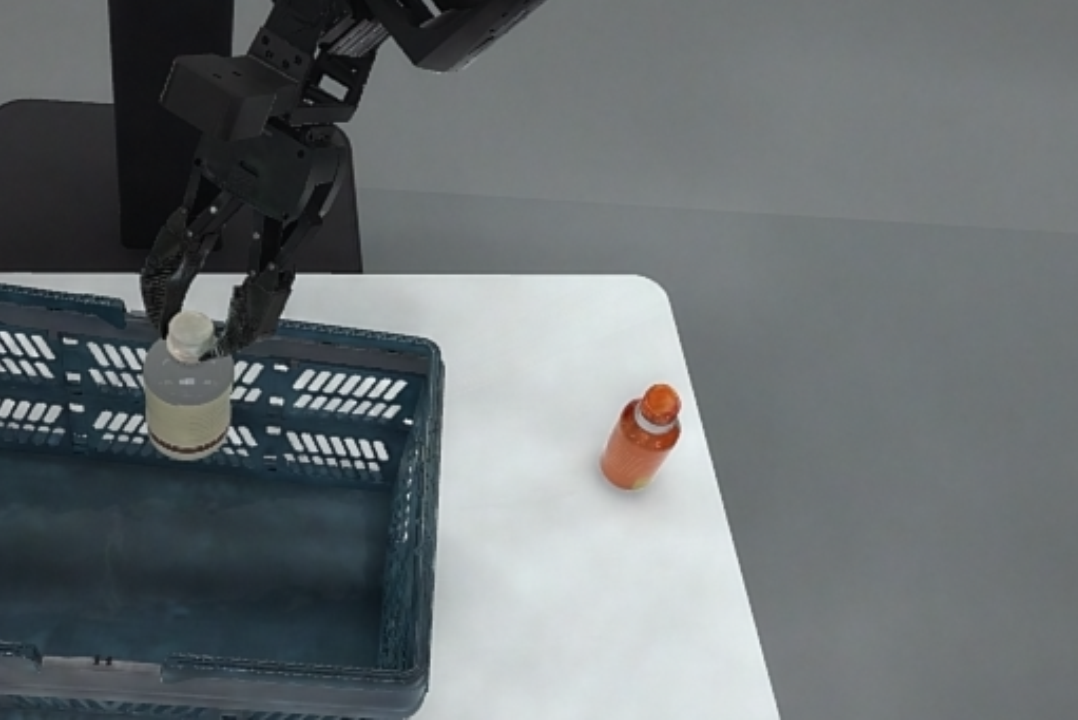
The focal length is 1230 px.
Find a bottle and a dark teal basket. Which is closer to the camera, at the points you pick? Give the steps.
Bottle: pixel (644, 444), depth ≈ 122.0 cm
Dark teal basket: pixel (146, 623), depth ≈ 107.8 cm
Comparison: 107.8 < 122.0
Answer: dark teal basket
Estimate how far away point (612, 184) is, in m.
2.675
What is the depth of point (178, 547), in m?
1.126
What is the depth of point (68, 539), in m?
1.105
